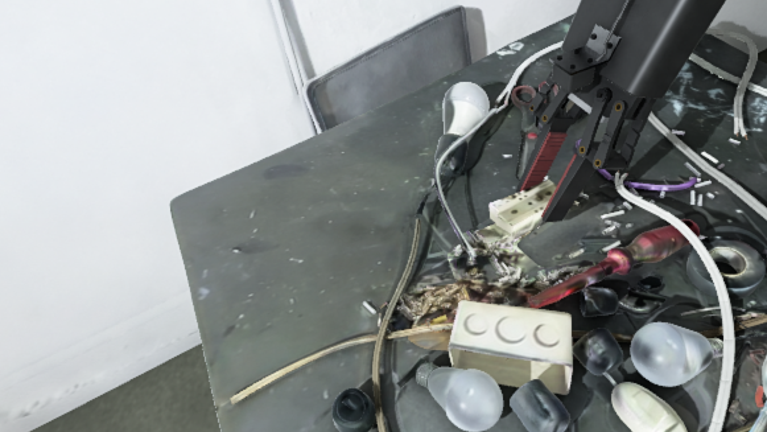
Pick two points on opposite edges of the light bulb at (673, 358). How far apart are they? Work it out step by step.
Real size ≈ 5.1 cm
Opposite edges: (665, 385), (683, 327)
Apparent size = √((683 - 665)² + (385 - 327)²) = 61 px
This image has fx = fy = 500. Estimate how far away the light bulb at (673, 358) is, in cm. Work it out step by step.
Distance from the camera = focal length × real size / apparent size = 500 × 5.1 / 61 = 41.8 cm
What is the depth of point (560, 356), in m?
0.411
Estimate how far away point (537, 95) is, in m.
0.461
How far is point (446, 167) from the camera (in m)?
0.632
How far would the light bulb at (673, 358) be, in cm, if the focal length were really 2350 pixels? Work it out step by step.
Distance from the camera = focal length × real size / apparent size = 2350 × 5.1 / 61 = 196.5 cm
